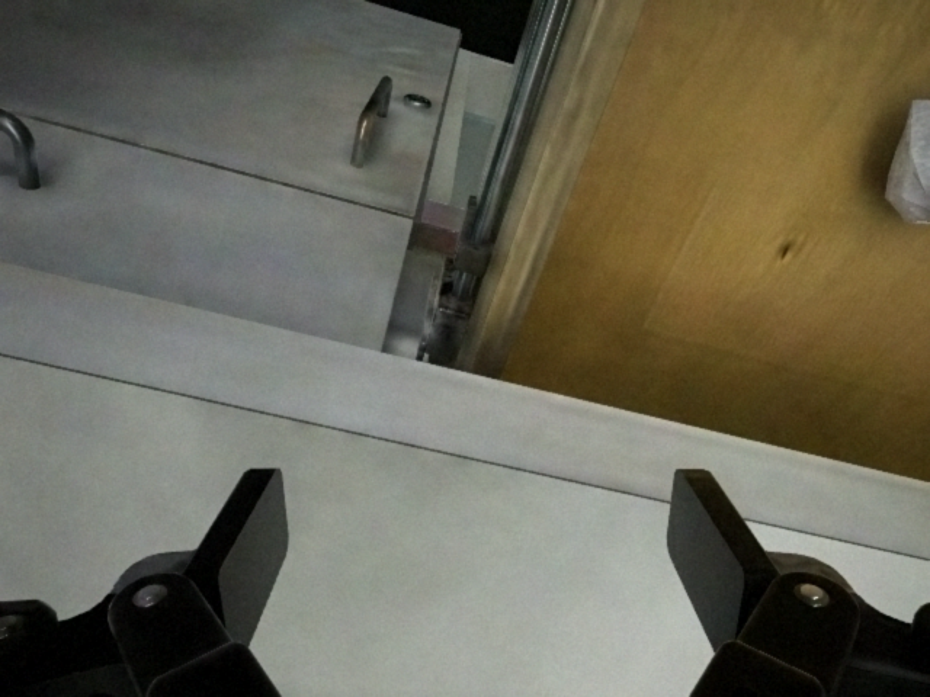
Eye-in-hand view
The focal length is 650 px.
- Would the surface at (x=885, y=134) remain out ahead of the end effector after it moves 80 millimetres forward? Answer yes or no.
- yes
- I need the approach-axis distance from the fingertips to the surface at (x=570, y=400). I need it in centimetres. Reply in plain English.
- Measured along the approach axis, the fingertips are short of the surface at (x=570, y=400) by 5.5 centimetres.
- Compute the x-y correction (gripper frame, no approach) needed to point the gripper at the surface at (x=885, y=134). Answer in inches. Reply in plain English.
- The in-plane displacement from the gripper axis to the surface at (x=885, y=134) amounts to 7.0 inches right and 2.9 inches up.
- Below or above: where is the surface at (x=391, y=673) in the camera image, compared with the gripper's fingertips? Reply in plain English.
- In the camera image, the surface at (x=391, y=673) is below the gripper's fingertips.
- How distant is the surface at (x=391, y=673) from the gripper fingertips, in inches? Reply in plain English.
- The Euclidean distance from the gripper fingertips to the surface at (x=391, y=673) is 5.1 inches.
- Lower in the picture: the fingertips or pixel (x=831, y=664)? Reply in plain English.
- In the picture, pixel (x=831, y=664) appears lower than the fingertips.
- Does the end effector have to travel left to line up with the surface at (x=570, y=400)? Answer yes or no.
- no
